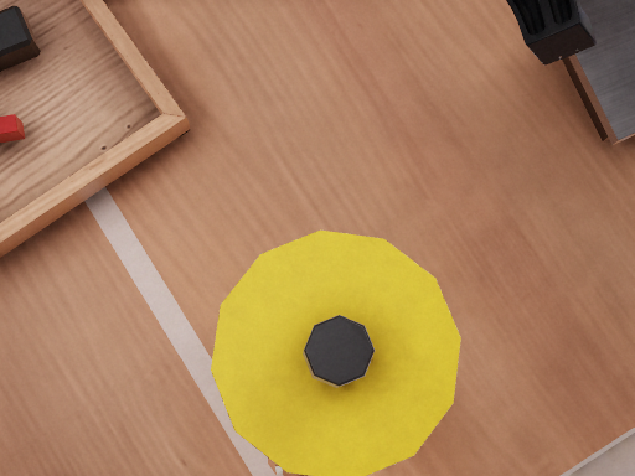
What's the distance to point (614, 117) from the camera position (millimeters)? Answer: Roughly 538 mm.
How far is point (148, 257) from me, looking through this camera (millimeters)? Answer: Close to 564 mm.
Judging from the image, how far is the yellow cylinder near (321, 324) from point (148, 257) (millimeters)? Answer: Around 216 mm.
